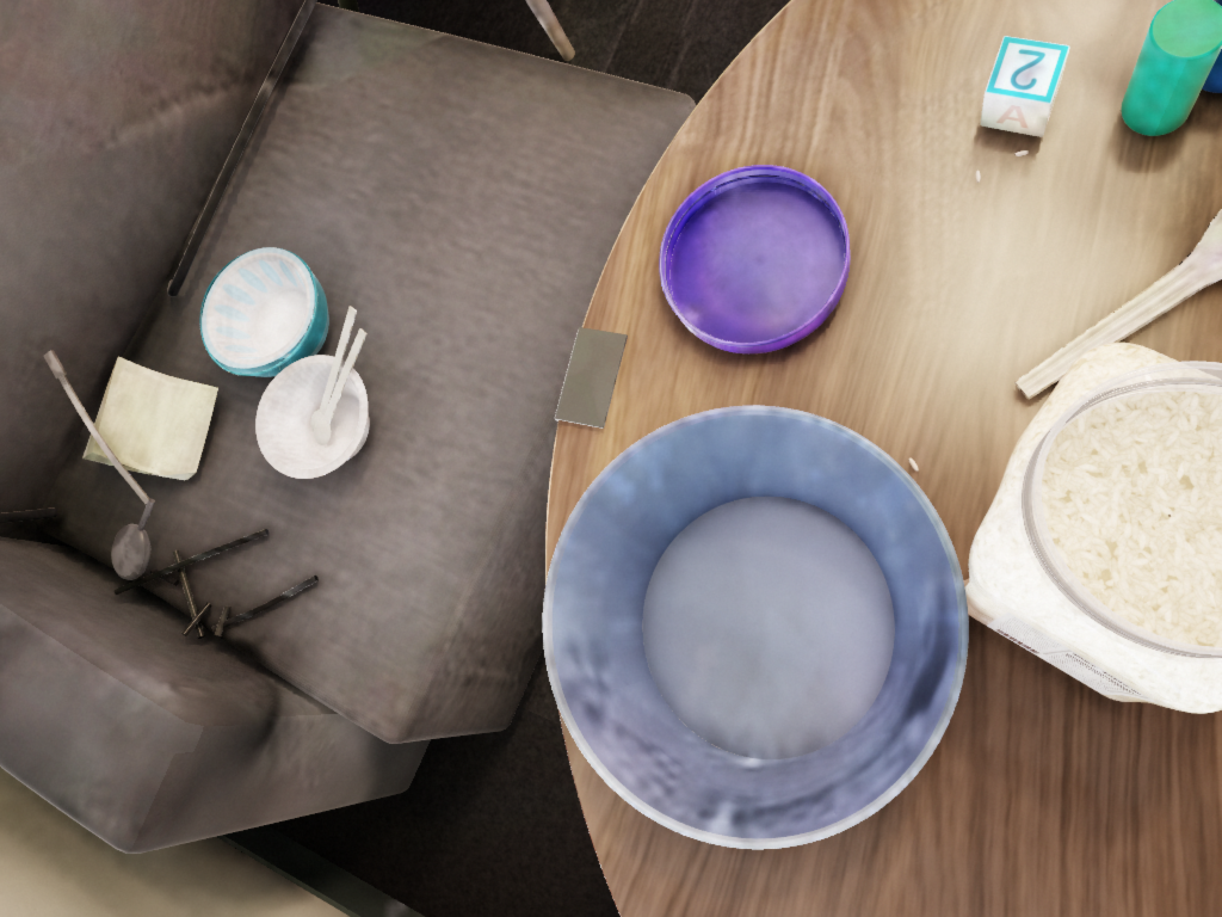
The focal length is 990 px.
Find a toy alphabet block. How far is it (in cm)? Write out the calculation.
Location: (1030, 91)
Edge pixels: (990, 76), (1056, 94)
Apparent size = sqrt((1056 - 990)^2 + (94 - 76)^2) = 68 px
Actual size: about 3.0 cm
Distance = focal length * actual size / apparent size = 990 * 3.0 / 68 = 43.7 cm
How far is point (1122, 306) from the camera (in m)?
0.445
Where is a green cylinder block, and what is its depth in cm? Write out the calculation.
Location: (1184, 59)
Edge pixels: (1139, 53), (1206, 77)
Apparent size = sqrt((1206 - 1139)^2 + (77 - 53)^2) = 71 px
Actual size: about 2.9 cm
Distance = focal length * actual size / apparent size = 990 * 2.9 / 71 = 40.4 cm
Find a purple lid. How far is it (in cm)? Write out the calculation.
Location: (722, 274)
Edge pixels: (658, 259), (849, 259)
Apparent size = 849 - 658 = 191 px
Actual size: about 9.4 cm
Distance = focal length * actual size / apparent size = 990 * 9.4 / 191 = 48.7 cm
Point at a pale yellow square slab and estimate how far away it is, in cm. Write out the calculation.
Location: (154, 413)
Edge pixels: (100, 406), (205, 439)
Apparent size = sqrt((205 - 100)^2 + (439 - 406)^2) = 110 px
Actual size: about 13.9 cm
Distance = focal length * actual size / apparent size = 990 * 13.9 / 110 = 125.1 cm
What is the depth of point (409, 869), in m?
1.592
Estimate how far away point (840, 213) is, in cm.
47.7
